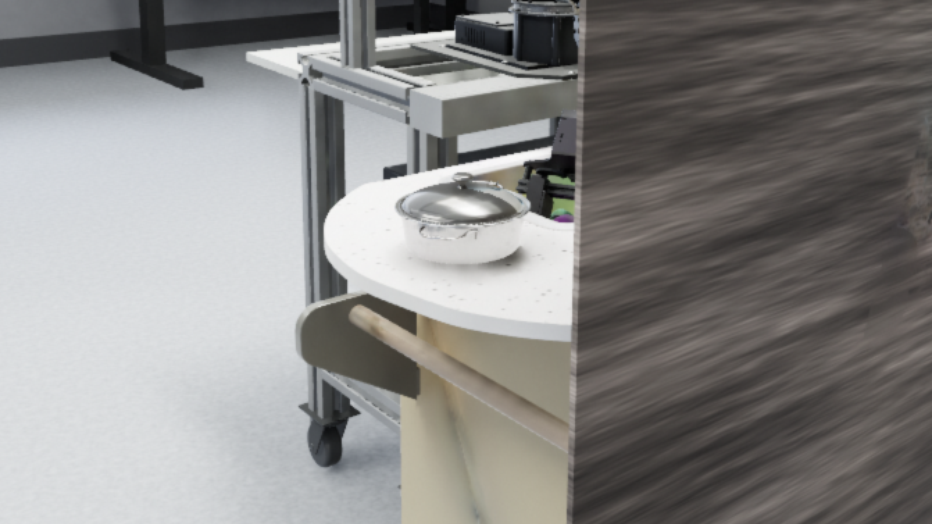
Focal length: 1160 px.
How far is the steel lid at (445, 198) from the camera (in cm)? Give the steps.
Real size ~ 8.3 cm
Edges: (404, 198), (519, 198)
Apparent size = 519 - 404 = 115 px
Depth = focal length * real size / apparent size = 1160 * 8.3 / 115 = 83.7 cm
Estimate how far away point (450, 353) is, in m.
1.008
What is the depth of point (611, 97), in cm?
63.8
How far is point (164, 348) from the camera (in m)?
1.921
